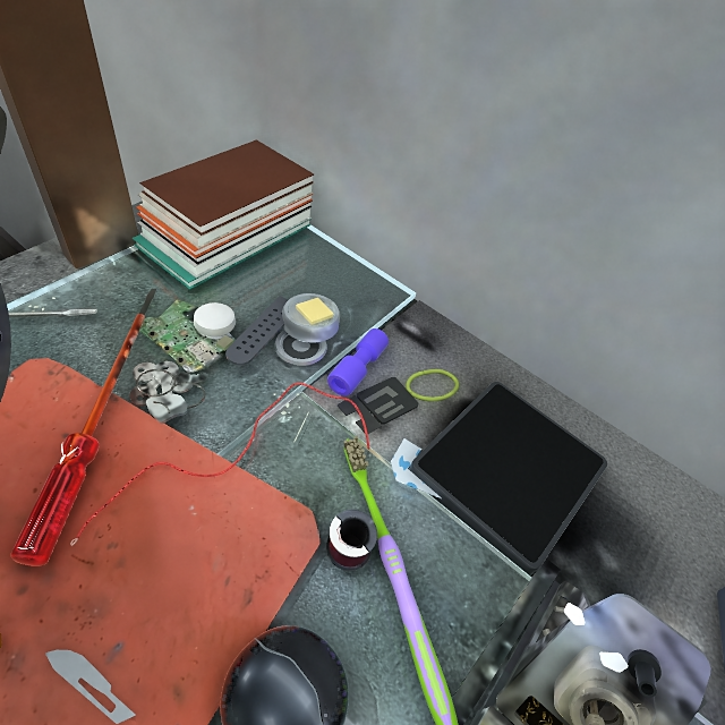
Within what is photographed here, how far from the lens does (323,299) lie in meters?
0.460

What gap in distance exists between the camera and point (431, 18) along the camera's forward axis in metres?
0.373

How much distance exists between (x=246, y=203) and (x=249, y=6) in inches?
7.35

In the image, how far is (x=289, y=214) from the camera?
1.739 feet

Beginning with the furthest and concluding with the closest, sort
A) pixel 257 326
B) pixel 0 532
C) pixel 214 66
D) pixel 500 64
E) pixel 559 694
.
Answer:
pixel 214 66 > pixel 257 326 > pixel 500 64 > pixel 0 532 > pixel 559 694

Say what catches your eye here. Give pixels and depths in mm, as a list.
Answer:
- teal notebook (172,271): 482 mm
- red screwdriver (74,446): 329 mm
- black square slab (487,446): 397 mm
- scalpel blade (69,663): 269 mm

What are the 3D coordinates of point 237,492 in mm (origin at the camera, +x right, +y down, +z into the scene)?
(-86, 89, 346)

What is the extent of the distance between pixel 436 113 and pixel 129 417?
33.8cm

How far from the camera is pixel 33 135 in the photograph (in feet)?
1.295

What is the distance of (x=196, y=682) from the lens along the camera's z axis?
273mm

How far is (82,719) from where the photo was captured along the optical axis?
256 mm

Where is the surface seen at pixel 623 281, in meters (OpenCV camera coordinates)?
(0.199, -0.062, 0.384)

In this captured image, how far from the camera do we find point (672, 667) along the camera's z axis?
23.8cm

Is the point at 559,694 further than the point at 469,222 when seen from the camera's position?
No

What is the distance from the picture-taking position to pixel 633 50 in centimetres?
30.5

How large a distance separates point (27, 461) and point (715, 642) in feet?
1.579

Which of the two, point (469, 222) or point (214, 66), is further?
point (214, 66)

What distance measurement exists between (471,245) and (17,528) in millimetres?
402
